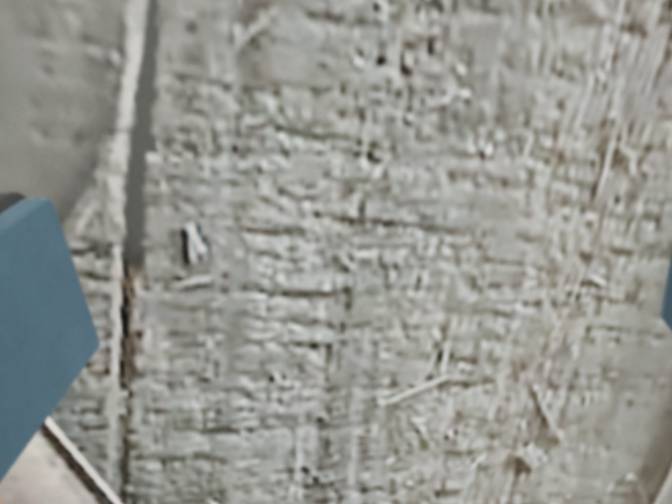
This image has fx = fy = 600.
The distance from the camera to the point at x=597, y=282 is 0.19 m.
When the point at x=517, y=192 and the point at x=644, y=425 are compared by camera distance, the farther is the point at x=644, y=425.
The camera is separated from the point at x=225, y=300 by 0.18 m.
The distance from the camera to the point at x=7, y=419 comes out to 0.07 m.
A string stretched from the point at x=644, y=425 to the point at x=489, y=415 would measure 0.06 m.
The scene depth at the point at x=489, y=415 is 0.20 m.
